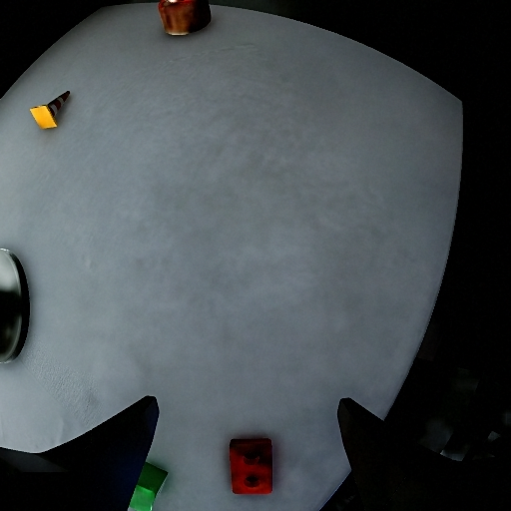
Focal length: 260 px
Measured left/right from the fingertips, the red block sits 0.5 centimeters to the left.
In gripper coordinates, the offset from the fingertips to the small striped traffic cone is 20.0 centimeters to the left, 18.6 centimeters up and 10.5 centimeters forward.
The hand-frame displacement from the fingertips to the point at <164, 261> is 5.4 centimeters to the left, 5.2 centimeters up and 6.9 centimeters forward.
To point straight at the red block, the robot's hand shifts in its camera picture down.
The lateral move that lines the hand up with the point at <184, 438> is 4.2 centimeters to the left.
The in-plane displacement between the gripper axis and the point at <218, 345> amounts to 1.9 centimeters to the left and 0.4 centimeters up.
